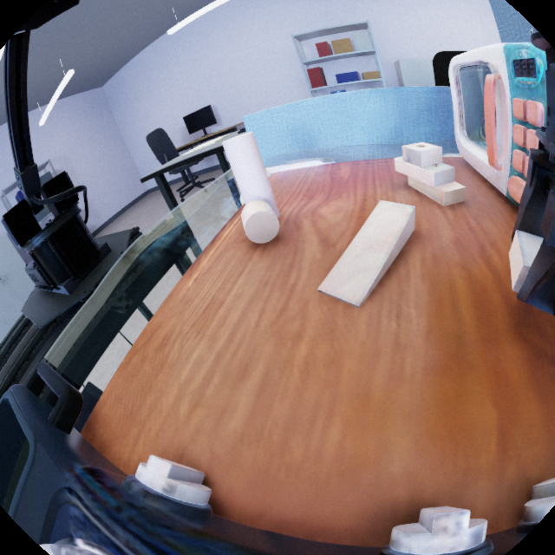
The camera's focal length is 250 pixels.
(1) depth from camera for the long wooden wedge block near [361, 277]
Solution: 139 mm
(2) The stove knob near [178, 476] or the white rectangular block near [444, 173], which one's closer?
Solution: The stove knob
(3) What distance separates the tall cylinder near [248, 159] from the camera?
Solution: 199 mm
(4) Depth estimate for the spot at pixel [516, 382], please.
Solution: 65 mm
(5) How far from the camera would you say the spot at pixel [63, 428] is?
Solution: 80 mm
(6) Does the gap between the lens and the spot at pixel [358, 423] exceed 140 mm?
Solution: No
